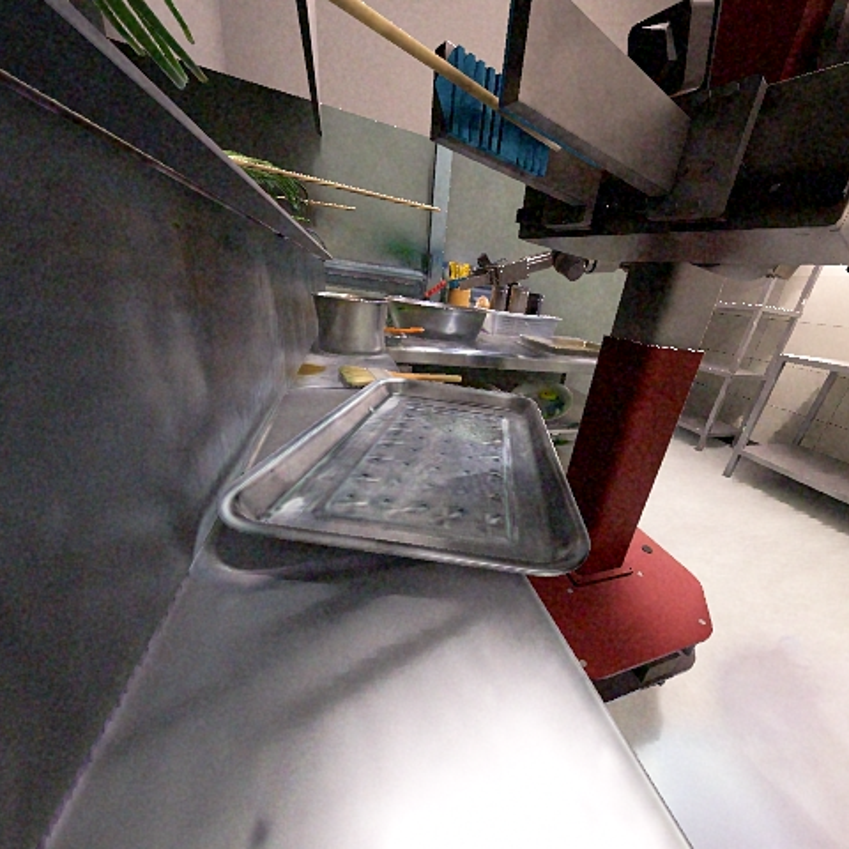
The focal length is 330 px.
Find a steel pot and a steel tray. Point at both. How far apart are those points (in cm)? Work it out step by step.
Steel pot: pixel (358, 322), depth ~ 58.5 cm
Steel tray: pixel (386, 467), depth ~ 25.7 cm
Gap across the image ~ 25.4 cm
Depth gap = 58.5 - 25.7 = 32.8 cm
Distance = sqrt(gap across the image**2 + depth gap**2) = sqrt(25.4**2 + 32.8**2) = 41.5 cm
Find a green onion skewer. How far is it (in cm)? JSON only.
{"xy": [128, 22], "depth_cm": 11.3}
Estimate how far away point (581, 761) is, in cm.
10.9
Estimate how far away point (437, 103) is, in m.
0.10
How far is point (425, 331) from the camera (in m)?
0.95
